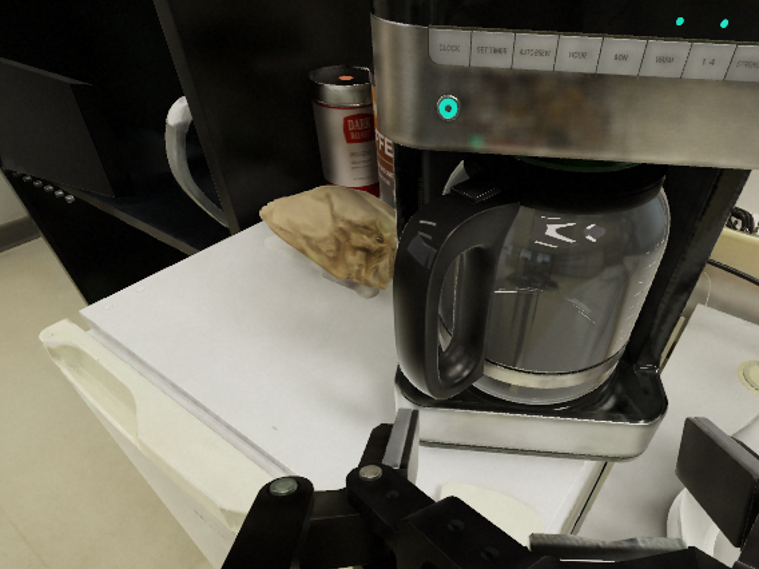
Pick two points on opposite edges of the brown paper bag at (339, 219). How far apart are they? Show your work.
Real size ≈ 10.0 cm
Opposite edges: (314, 268), (355, 189)
Size in pixels = √((355 − 314)² + (268 − 189)²) = 89 px
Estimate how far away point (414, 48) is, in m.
0.181
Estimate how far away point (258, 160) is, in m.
0.581
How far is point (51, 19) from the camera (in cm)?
103.3
